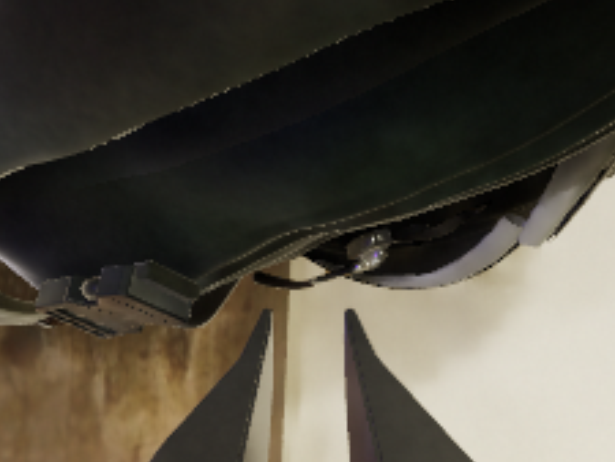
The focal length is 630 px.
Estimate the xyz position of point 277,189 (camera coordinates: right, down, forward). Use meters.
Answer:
(-0.006, -0.008, 0.137)

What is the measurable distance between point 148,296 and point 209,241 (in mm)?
22

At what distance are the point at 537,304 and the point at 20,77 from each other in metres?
0.348

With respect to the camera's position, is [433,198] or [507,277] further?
[507,277]

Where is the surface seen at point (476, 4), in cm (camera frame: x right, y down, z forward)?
(2.4, -3.1, 9.1)

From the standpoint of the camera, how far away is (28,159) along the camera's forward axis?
137 millimetres

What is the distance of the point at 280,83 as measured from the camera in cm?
11.2

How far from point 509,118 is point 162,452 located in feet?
0.324

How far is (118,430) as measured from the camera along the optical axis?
0.456 meters

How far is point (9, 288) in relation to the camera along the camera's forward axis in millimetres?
403

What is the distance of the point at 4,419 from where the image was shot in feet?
1.328

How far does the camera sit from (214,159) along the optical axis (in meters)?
0.136

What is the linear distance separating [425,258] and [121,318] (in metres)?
0.093

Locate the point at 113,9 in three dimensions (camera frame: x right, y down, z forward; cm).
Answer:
(-3.1, -3.5, 10.3)

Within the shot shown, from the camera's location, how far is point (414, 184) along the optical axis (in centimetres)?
12.4

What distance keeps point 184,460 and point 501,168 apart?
0.089 meters

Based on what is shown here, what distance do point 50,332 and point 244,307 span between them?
156 mm

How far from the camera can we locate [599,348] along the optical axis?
367mm

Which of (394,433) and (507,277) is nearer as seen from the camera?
(394,433)

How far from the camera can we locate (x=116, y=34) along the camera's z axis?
0.346ft
